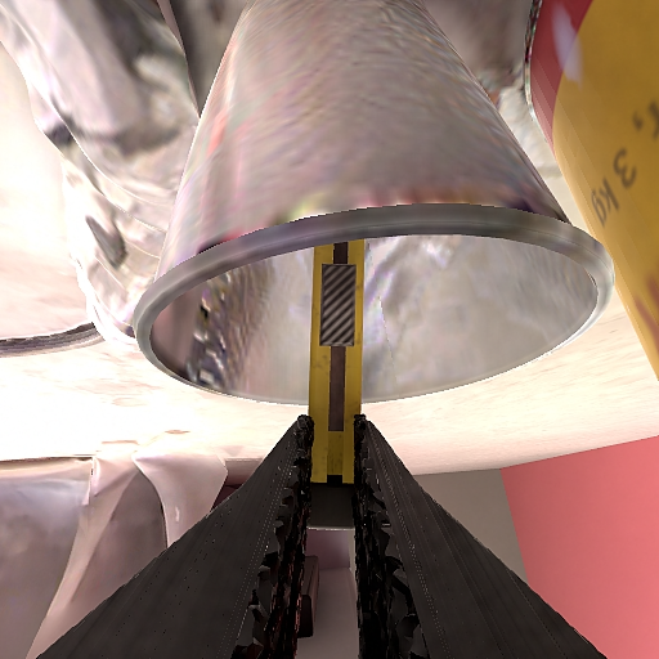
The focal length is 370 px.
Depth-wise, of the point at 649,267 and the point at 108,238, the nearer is the point at 649,267.
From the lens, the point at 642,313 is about 0.10 m away.
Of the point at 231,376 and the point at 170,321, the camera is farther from the point at 231,376.
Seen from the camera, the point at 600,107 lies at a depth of 0.10 m.
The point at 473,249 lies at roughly 0.11 m from the camera.
